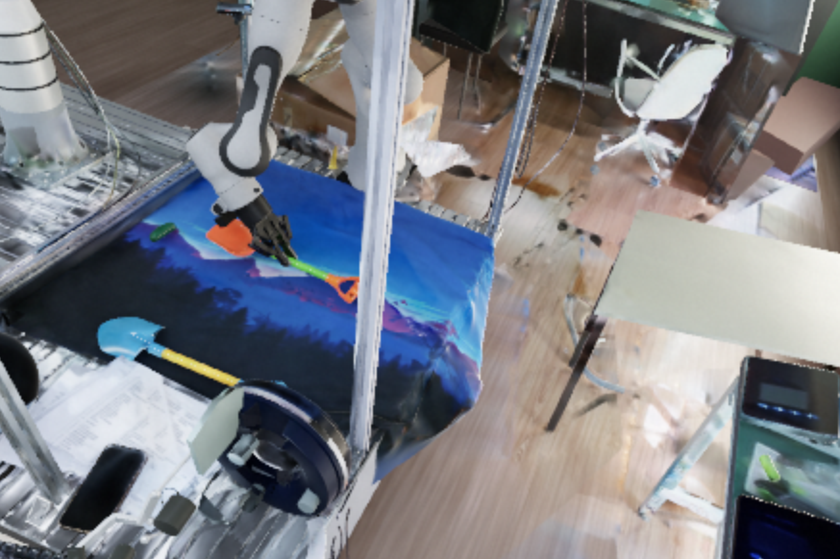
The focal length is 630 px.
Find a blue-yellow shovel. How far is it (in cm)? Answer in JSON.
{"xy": [131, 335], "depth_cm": 127.2}
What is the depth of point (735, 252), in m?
2.098
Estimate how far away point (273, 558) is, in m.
1.031
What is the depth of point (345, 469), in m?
0.976
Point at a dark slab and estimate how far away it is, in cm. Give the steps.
Location: (798, 398)
Opposite edges: (742, 389), (839, 409)
Size in the image = √((839 - 742)² + (409 - 389)²) = 99 px
Actual size ≈ 24.3 cm
Distance from the camera = focal length × actual size / size in the image = 630 × 24.3 / 99 = 154.6 cm
